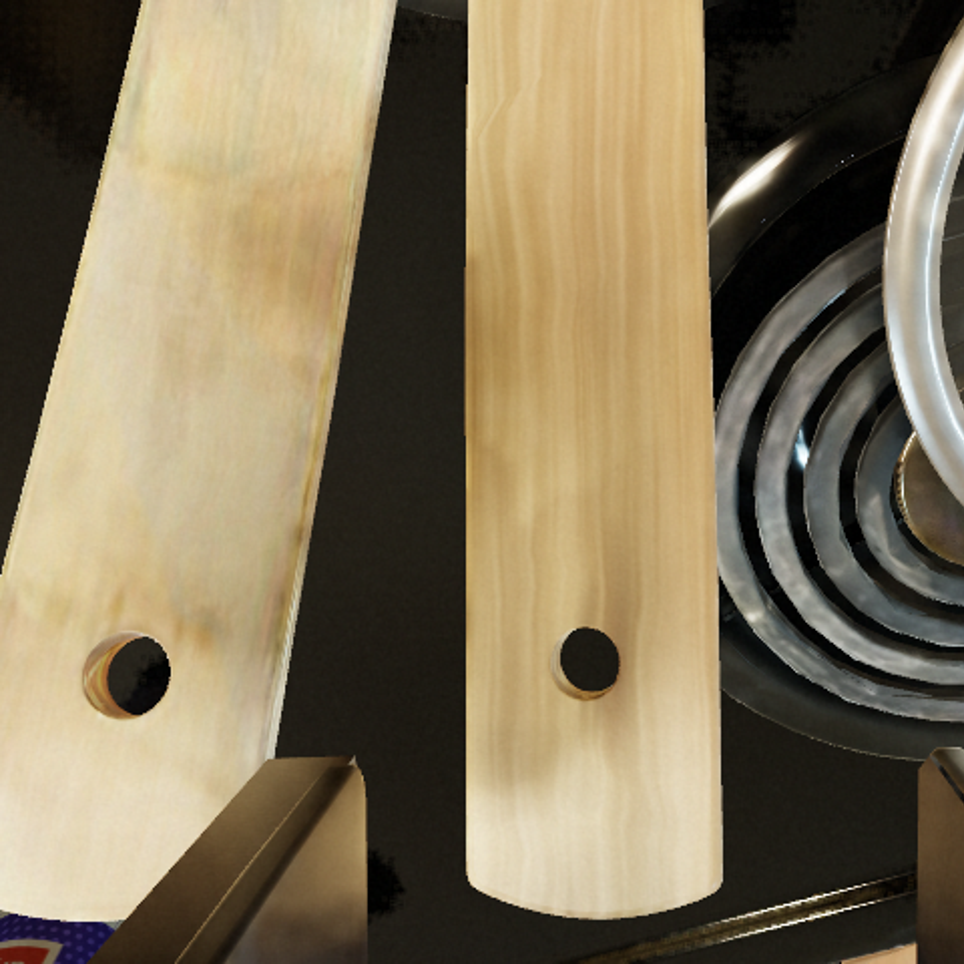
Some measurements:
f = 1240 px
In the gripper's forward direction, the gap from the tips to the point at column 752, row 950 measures 10.6 inches.
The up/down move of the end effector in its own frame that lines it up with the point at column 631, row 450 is 1.1 inches up.
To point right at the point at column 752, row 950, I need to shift 1.2 inches to the right and 5.3 inches down.
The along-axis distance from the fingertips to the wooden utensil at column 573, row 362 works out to 1.4 inches.
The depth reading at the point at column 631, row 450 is 4.6 inches.
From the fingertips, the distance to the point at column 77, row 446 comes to 2.5 inches.
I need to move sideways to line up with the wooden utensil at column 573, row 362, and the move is 0.3 inches to the left.
